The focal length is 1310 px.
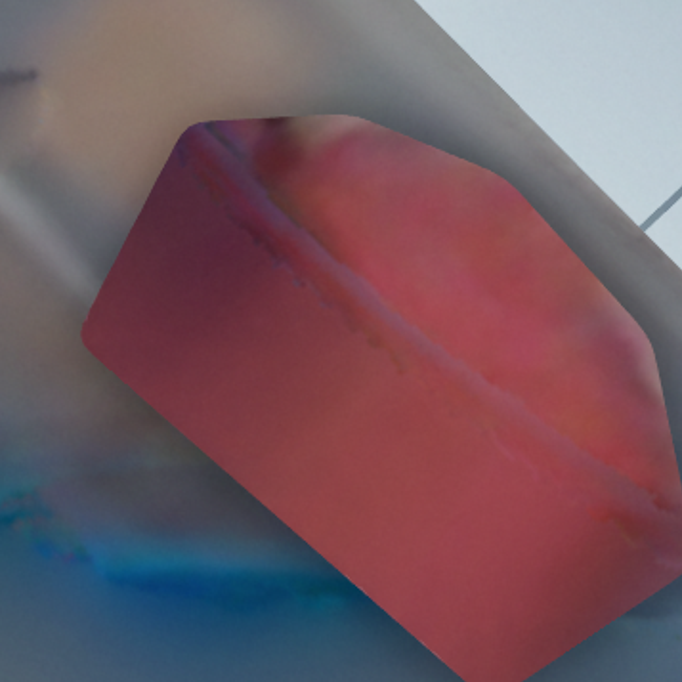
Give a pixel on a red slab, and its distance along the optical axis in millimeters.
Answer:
[484, 486], 262 millimeters

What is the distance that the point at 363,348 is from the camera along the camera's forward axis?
0.266 m

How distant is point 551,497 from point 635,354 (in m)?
0.035

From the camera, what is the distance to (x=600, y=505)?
26.5 centimetres

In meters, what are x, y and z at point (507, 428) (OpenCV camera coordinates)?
(0.033, 0.018, 0.264)

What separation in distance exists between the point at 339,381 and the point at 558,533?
54mm

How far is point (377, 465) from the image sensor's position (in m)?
0.265

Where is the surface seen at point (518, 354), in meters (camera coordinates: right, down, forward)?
(0.036, 0.003, 0.268)

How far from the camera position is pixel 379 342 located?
26.6cm

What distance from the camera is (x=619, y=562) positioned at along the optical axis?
265 mm

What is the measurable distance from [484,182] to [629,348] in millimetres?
45

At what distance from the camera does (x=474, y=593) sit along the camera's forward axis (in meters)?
0.262

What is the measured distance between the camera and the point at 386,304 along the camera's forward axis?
26.7cm

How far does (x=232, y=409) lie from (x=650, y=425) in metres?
0.085

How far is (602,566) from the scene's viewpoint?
26.4cm
